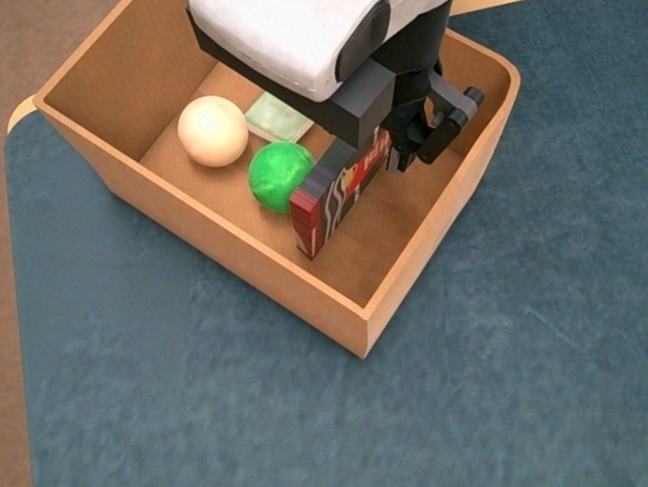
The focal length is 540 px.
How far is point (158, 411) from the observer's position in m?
0.454

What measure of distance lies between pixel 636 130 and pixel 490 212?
0.176 metres

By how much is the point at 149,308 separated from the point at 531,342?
33.7 cm

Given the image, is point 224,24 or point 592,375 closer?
point 224,24

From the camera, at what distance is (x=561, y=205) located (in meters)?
0.506

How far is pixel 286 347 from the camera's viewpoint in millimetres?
469

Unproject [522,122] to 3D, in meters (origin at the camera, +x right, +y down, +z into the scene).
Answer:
(0.199, -0.120, 0.541)

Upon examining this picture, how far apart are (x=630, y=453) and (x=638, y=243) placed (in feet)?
0.612

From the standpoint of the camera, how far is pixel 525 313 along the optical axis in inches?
18.52

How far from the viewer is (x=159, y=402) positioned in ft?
1.497

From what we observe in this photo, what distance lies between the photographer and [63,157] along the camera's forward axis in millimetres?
547

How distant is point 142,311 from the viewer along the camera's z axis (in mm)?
486

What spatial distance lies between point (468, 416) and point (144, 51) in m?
0.410

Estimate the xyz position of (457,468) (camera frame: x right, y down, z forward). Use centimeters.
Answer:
(10.8, 18.1, 42.6)

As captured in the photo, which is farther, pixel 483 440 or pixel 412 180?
pixel 412 180

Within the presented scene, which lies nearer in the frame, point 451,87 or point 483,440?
point 451,87

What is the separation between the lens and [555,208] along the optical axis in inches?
19.90
